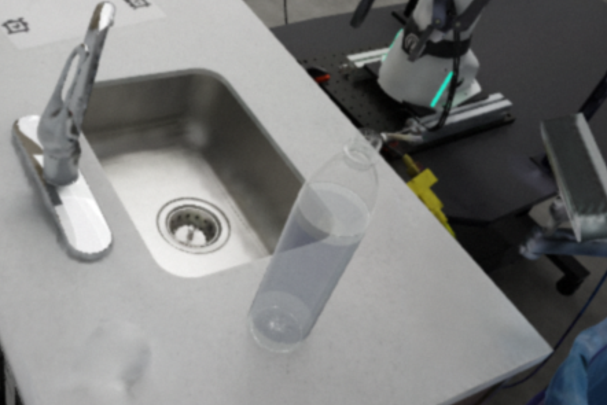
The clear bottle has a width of 7.1 cm.
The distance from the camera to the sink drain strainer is 112.3 cm.
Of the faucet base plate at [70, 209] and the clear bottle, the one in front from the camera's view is the clear bottle.
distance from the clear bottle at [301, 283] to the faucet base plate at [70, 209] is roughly 31.0 cm
